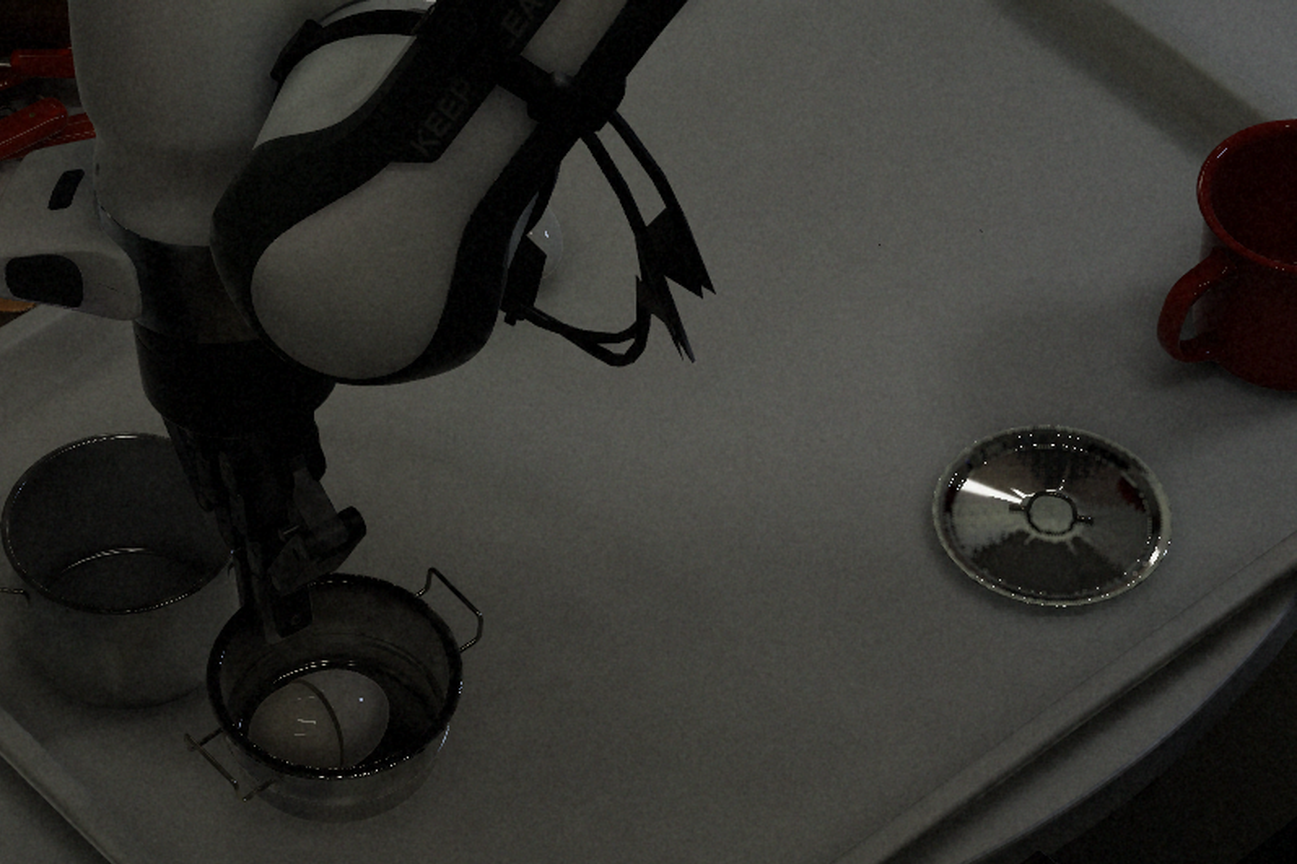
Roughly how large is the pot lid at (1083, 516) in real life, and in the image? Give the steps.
Real size ≈ 10.0 cm
Opposite edges: (932, 516), (1172, 516)
Apparent size = 1172 - 932 = 240 px
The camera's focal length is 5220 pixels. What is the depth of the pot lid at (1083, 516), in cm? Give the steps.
Depth = focal length × real size / apparent size = 5220 × 10.0 / 240 = 217.5 cm
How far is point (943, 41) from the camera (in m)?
2.376
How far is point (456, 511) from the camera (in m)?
2.189
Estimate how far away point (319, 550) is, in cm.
192.6
